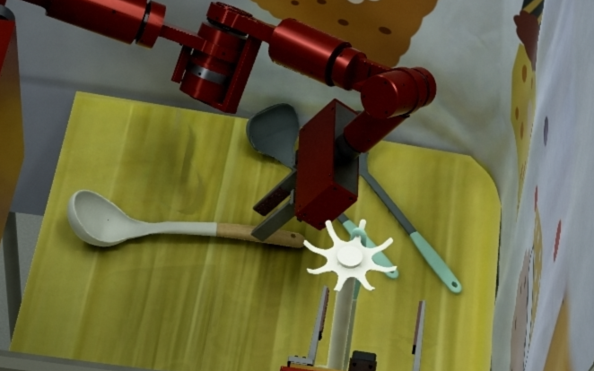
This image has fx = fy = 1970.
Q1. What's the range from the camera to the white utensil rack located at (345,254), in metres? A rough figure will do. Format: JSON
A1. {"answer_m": 2.1}

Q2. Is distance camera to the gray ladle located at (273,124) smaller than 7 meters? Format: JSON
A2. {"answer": true}

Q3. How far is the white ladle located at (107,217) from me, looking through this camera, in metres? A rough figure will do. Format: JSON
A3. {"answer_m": 2.7}

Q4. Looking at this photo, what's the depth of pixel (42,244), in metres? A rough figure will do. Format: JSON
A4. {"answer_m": 2.6}

